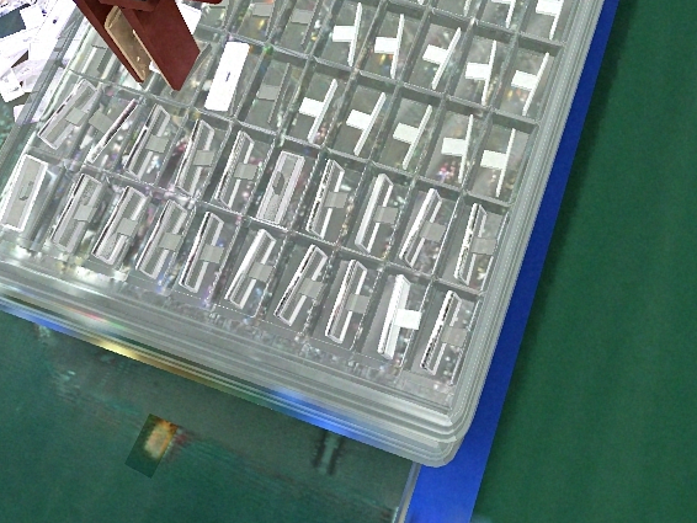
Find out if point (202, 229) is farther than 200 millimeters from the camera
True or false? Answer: true
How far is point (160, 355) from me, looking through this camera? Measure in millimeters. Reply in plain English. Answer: In this image, the depth of point (160, 355) is roughly 404 millimeters.
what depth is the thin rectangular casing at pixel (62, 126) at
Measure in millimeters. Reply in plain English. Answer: Seen from the camera, the thin rectangular casing at pixel (62, 126) lies at a depth of 410 millimeters.
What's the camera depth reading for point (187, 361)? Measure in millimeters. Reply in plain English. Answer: Point (187, 361) lies at roughly 400 millimeters from the camera.
